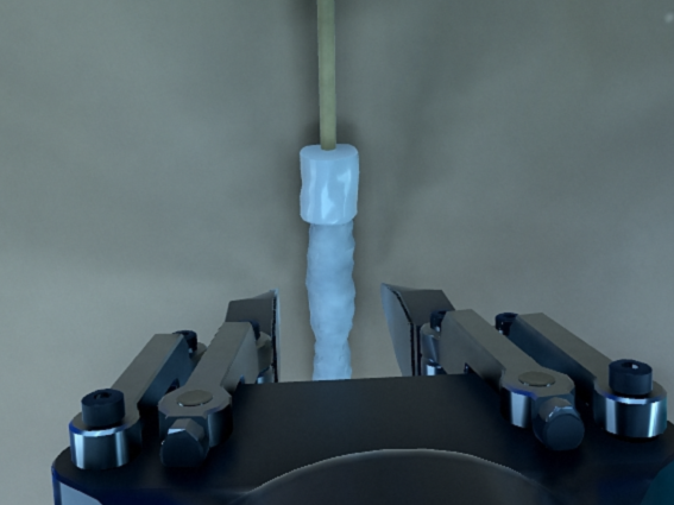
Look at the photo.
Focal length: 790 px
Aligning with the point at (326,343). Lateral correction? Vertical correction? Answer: 0.1cm to the left, 1.7cm down
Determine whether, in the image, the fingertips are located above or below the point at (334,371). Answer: above
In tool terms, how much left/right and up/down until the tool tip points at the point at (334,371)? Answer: 0.2cm to the right, 2.6cm down
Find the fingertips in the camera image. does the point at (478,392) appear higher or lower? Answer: lower
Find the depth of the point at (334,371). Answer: 24.2cm
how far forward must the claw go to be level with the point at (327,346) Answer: 0.6cm
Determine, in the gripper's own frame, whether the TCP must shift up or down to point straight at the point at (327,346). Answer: down
